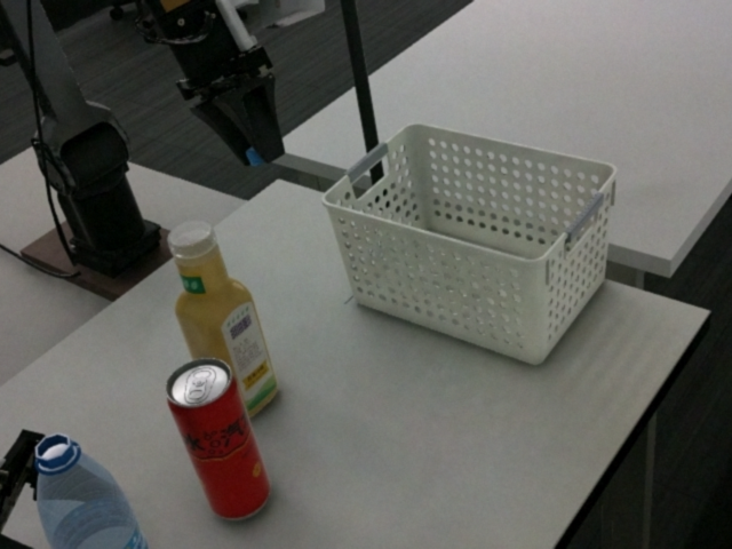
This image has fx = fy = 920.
Query: i need the depth for the spot at pixel <382, 326>
A) 0.47 meters
B) 1.43 meters
C) 0.68 meters
D) 0.98 meters
Result: D)
Query: How far away from the viewer does the white basket at <533, 300> sit?
A) 1.85 meters
B) 0.84 meters
Result: B)
Query: i need the depth for the yellow drink bottle at <235, 327>
A) 1.77 meters
B) 0.19 meters
C) 0.40 meters
D) 0.84 meters
Result: D)
Query: Could you estimate how far the clear water bottle at <97, 504> is from the camera?
A) 0.68 meters
B) 0.36 meters
C) 1.28 meters
Result: A)
Query: How far would I have to move to get from the white basket at <533, 300> to the clear water bottle at <97, 504> in a straight line?
A) 0.86 meters
B) 0.59 meters
C) 0.41 meters
Result: C)
Query: Give the depth of the spot at pixel <617, 248> relative to the camera.
A) 1.03 meters
B) 1.60 meters
Result: A)
Query: Could you estimate how far the red soda can at <215, 450> is from the camera?
A) 1.18 meters
B) 0.47 meters
C) 0.75 meters
D) 0.30 meters
Result: C)
Query: So how far away from us is the spot at pixel <232, 357> in this picture?
A) 0.86 meters
B) 2.41 meters
C) 4.04 meters
D) 1.44 meters
Result: A)
